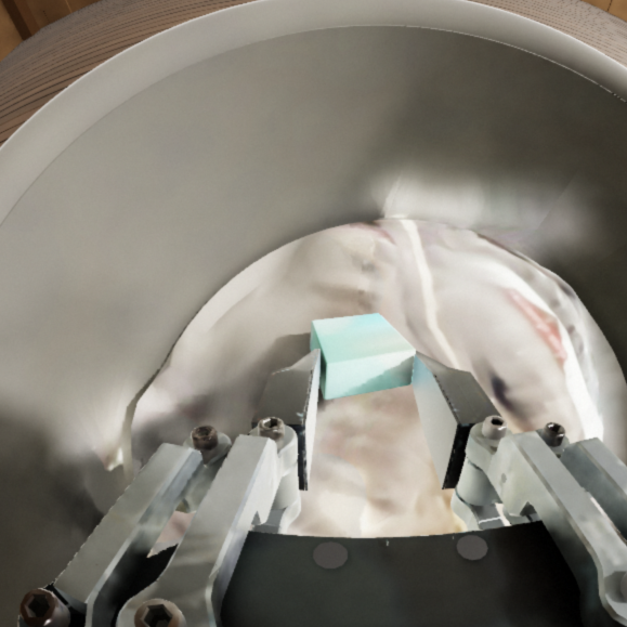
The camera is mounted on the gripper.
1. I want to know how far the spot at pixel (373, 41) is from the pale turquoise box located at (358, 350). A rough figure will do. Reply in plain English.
My estimate is 14 centimetres.
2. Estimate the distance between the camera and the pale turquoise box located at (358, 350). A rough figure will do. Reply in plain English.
It's about 12 centimetres away.
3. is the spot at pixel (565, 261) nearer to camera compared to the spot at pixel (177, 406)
no
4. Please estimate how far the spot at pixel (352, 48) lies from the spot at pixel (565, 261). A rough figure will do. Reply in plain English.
About 18 centimetres, straight-line.
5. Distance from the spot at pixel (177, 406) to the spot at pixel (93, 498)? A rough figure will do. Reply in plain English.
It comes to 7 centimetres.
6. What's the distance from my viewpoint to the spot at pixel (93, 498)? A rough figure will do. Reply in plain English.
About 13 centimetres.
